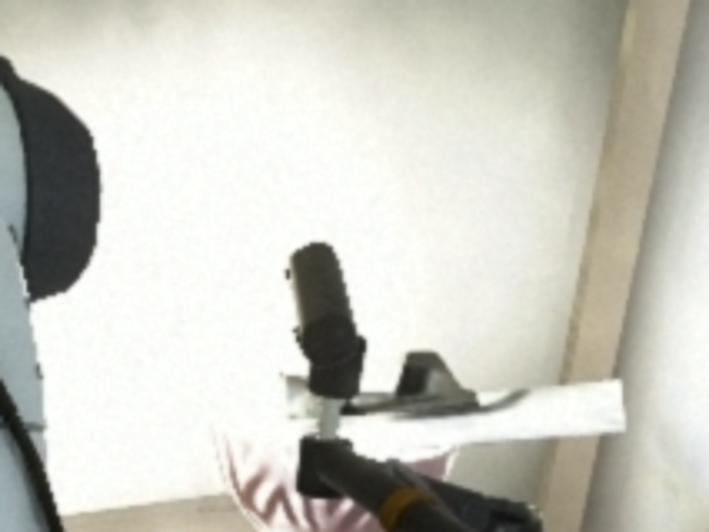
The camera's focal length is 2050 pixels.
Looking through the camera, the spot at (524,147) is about 262 centimeters away.
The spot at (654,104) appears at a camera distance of 273 centimeters.
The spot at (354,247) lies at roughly 247 centimeters from the camera.
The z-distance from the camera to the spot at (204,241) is 232 centimeters.
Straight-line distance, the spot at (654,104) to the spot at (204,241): 72 centimeters.
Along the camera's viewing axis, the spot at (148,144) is 223 centimeters out.
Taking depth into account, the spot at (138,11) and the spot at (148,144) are 15 centimeters apart.
